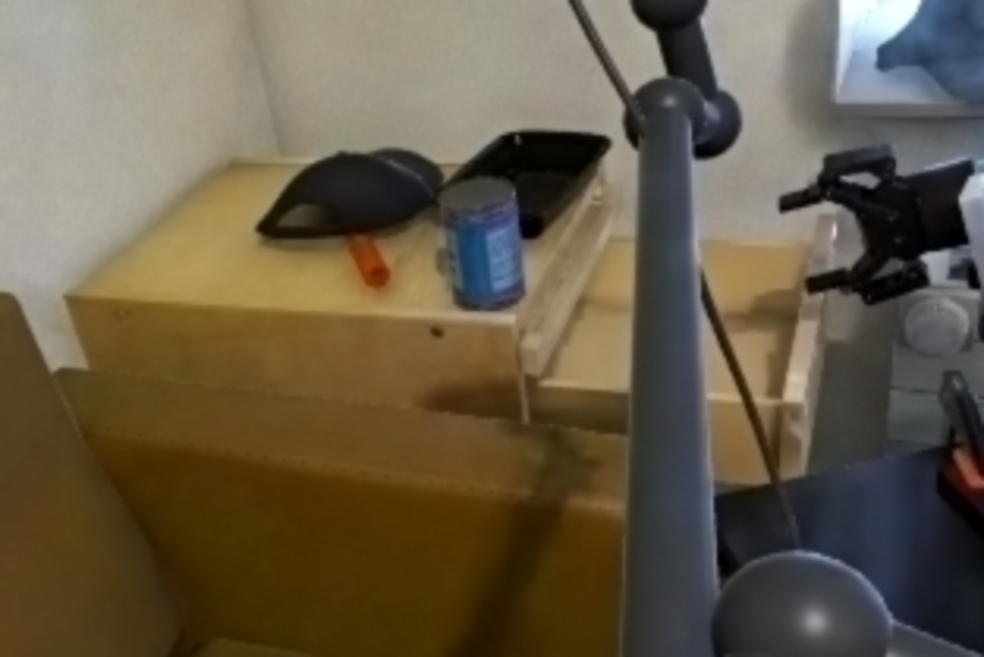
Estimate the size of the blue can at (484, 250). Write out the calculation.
Actual size ~ 13.1 cm
Edges: (474, 179), (493, 310)
Apparent size = sqrt((493 - 474)**2 + (310 - 179)**2) = 132 px
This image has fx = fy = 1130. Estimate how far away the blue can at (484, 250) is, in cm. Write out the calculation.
Depth = focal length * actual size / apparent size = 1130 * 13.1 / 132 = 112.1 cm
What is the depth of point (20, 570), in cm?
105.8
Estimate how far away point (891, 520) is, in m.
0.777
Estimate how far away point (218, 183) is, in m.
1.547
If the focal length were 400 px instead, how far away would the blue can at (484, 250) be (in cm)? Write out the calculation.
Depth = focal length * actual size / apparent size = 400 * 13.1 / 132 = 39.7 cm
